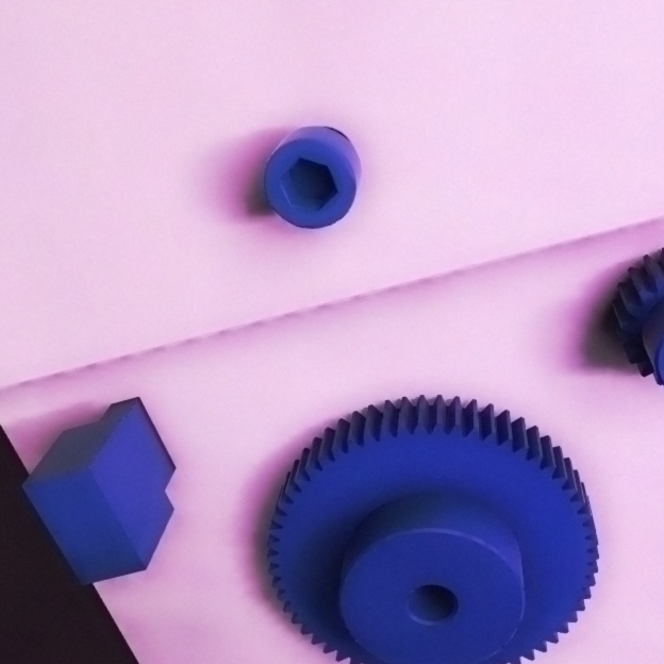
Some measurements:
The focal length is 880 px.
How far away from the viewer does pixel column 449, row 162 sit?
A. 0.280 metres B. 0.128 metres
B

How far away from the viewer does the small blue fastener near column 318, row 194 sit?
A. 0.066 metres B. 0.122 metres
B

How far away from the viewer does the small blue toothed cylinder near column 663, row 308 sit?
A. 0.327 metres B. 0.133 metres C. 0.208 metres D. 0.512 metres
B

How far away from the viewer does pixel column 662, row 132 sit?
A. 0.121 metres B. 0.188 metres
A

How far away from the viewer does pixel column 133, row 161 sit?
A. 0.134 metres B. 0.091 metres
A

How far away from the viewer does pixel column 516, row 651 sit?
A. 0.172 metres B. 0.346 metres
A

